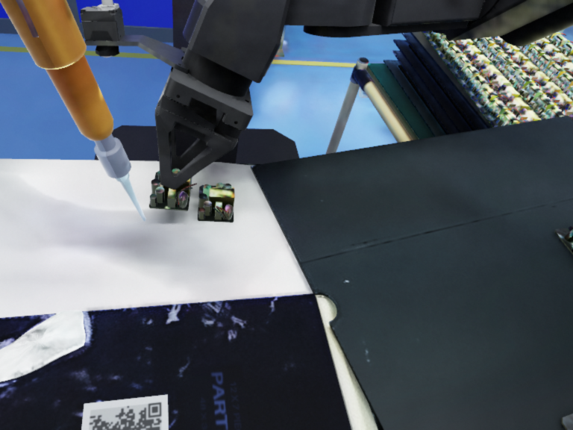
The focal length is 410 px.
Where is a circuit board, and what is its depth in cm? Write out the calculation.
Position in the image: (216, 207)
Endpoints: (198, 201), (234, 203)
Span in pixels = sqrt((234 - 198)^2 + (203 - 201)^2) = 36 px
Physical span: about 3.5 cm
Distance = focal length * physical span / span in pixels = 410 * 3.5 / 36 = 39.9 cm
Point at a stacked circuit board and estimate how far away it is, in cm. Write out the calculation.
Position in the image: (482, 83)
Endpoints: (463, 88), (491, 83)
Span in pixels = sqrt((491 - 463)^2 + (88 - 83)^2) = 28 px
Physical span: about 5.0 cm
Distance = focal length * physical span / span in pixels = 410 * 5.0 / 28 = 73.2 cm
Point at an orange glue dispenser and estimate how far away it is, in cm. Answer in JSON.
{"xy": [48, 30], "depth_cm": 16.0}
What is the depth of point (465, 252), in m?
0.405
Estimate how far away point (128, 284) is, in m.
0.348
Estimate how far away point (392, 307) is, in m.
0.356
